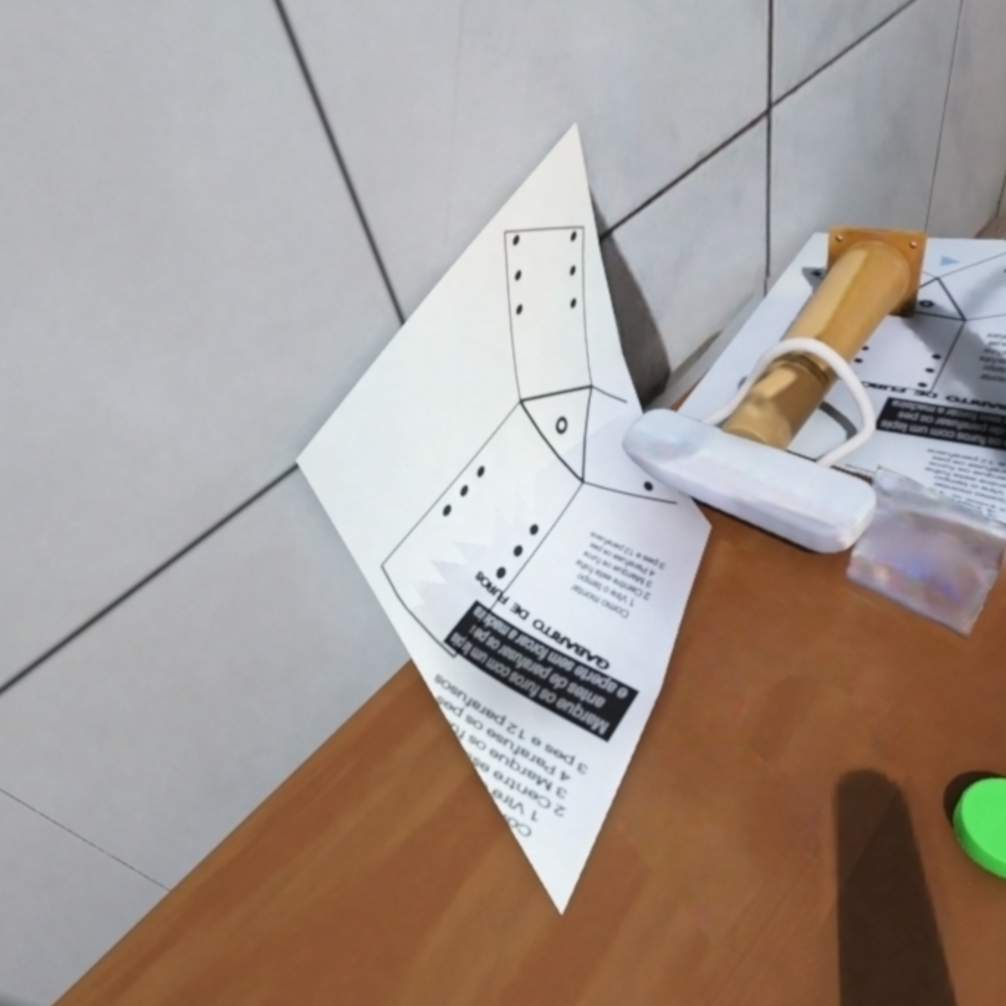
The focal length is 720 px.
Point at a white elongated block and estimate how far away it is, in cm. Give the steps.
Location: (759, 480)
Endpoints: (732, 513), (809, 338)
Size in pixels = sqrt((809 - 732)^2 + (513 - 338)^2) = 191 px
Real size ≈ 10.5 cm
Distance = focal length * real size / size in pixels = 720 * 10.5 / 191 = 39.6 cm
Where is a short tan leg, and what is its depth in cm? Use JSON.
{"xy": [850, 302], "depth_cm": 43.8}
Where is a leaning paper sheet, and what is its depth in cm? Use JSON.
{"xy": [520, 659], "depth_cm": 35.6}
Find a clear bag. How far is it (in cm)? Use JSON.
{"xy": [933, 541], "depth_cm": 34.3}
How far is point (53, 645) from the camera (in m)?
0.28
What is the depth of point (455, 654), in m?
0.36
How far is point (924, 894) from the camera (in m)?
0.26
